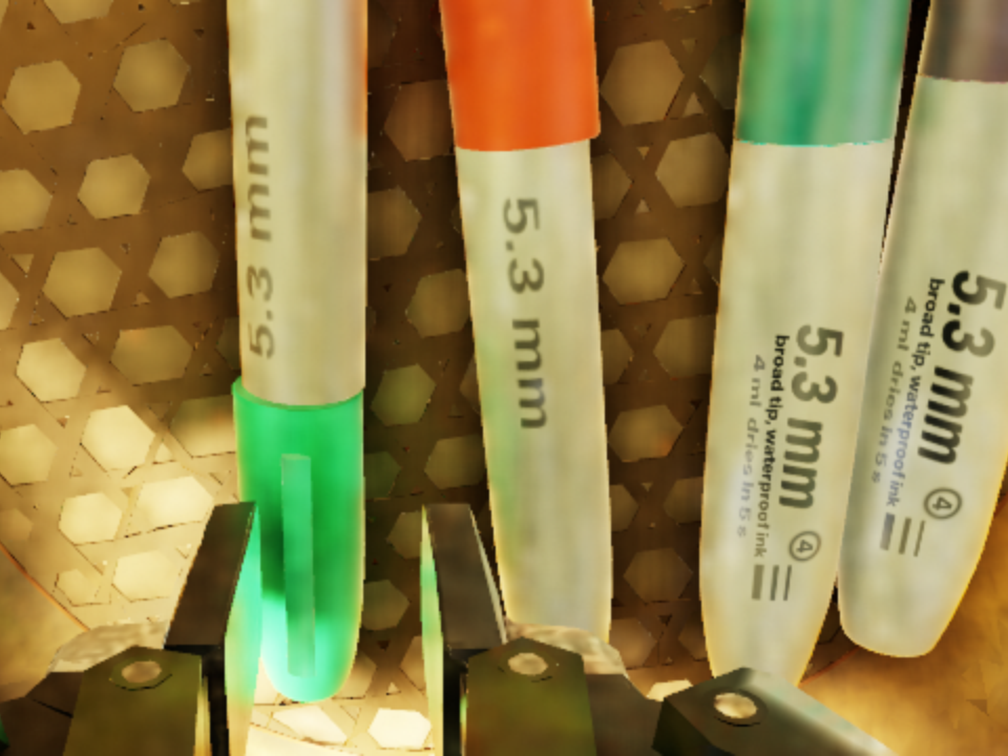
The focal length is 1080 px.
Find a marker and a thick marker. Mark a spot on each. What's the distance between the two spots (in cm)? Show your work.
Marker: pixel (763, 513), depth ≈ 15.2 cm
Thick marker: pixel (536, 190), depth ≈ 13.5 cm
Gap in the image plane ≈ 5.5 cm
Depth gap = 15.2 - 13.5 = 1.7 cm
Distance = √(gap in the image plane² + depth gap²) = √(5.5² + 1.7²) = 5.8 cm
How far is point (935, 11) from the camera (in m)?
0.13
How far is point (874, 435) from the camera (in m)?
0.15
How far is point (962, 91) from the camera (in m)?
0.13
